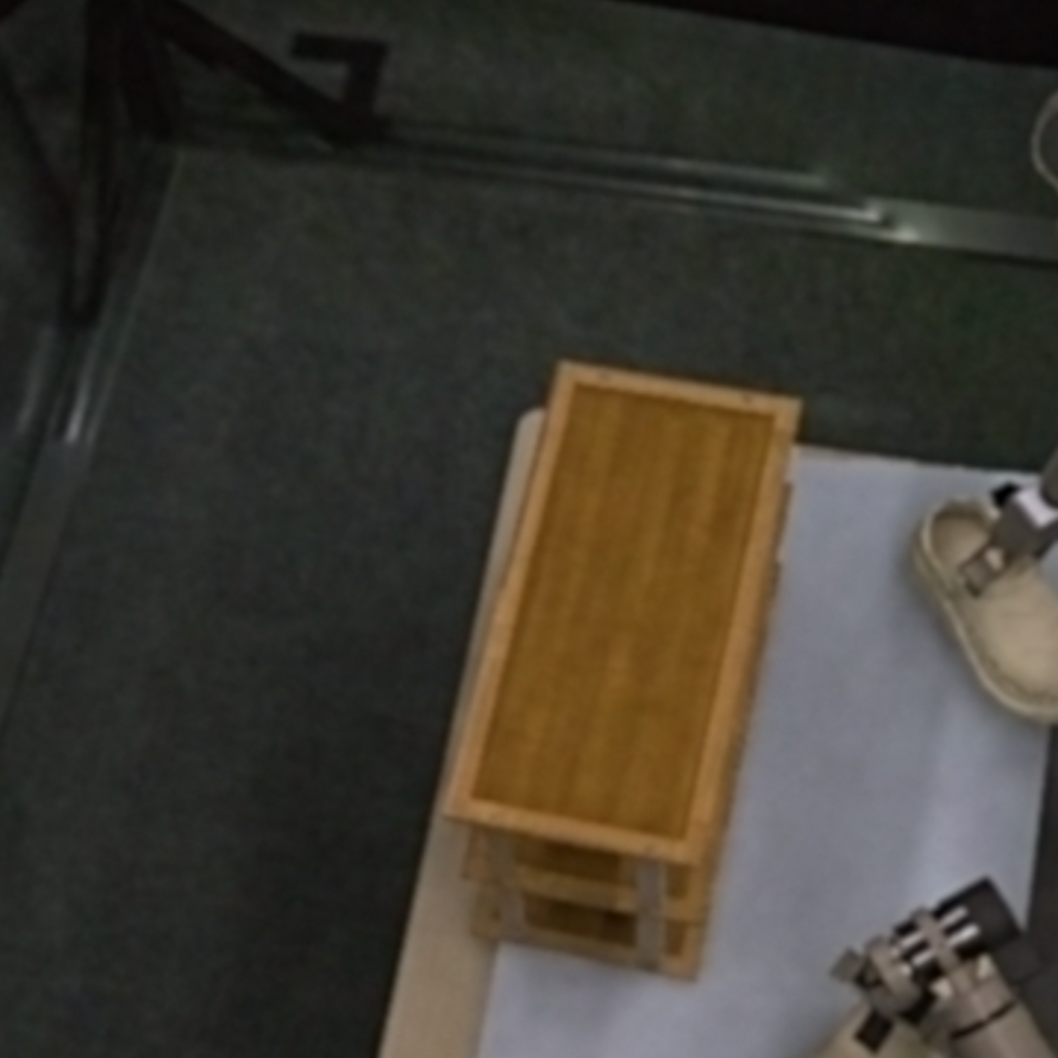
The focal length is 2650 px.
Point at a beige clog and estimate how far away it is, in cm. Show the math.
Position in the image: (1027, 618)
Endpoints: (961, 650), (1048, 582)
Apparent size = √((1048 - 961)² + (650 - 582)²) = 110 px
True size ≈ 11.2 cm
Distance = focal length × true size / apparent size = 2650 × 11.2 / 110 = 269.8 cm
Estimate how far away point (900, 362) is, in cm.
357.4
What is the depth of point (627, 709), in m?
2.332
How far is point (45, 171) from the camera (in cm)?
387.5
